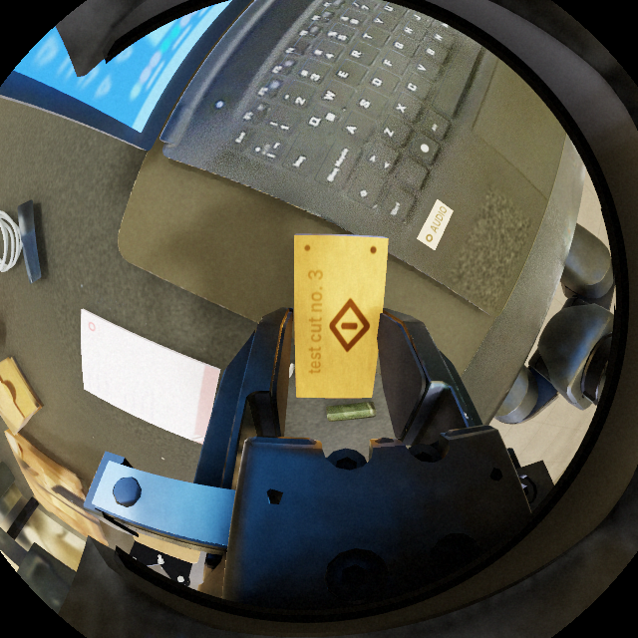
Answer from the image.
**Estimate the camera's range to the small green rod near [338, 412].
A) 13.8 in
B) 7.7 in**
B)

**Estimate the camera's range to the engraved wooden tag near [336, 267].
A) 3.7 in
B) 5.8 in**
A)

**What's the z-distance of the white notepad near [177, 377] from the camera?
A) 2.2 in
B) 7.5 in
C) 4.0 in**
B)

**Need the farther of the white coiled cable near [17, 255] and the spot at [563, 138] from the camera.
A) the spot at [563, 138]
B) the white coiled cable near [17, 255]**
B)

**Who's farther from the camera here, the spot at [585, 437] or the spot at [503, 101]?
A) the spot at [503, 101]
B) the spot at [585, 437]**
A)

**If I'm looking through this camera, how far away is the spot at [296, 179]?
A) 8.5 in
B) 4.8 in
C) 2.8 in
D) 14.9 in**
B)

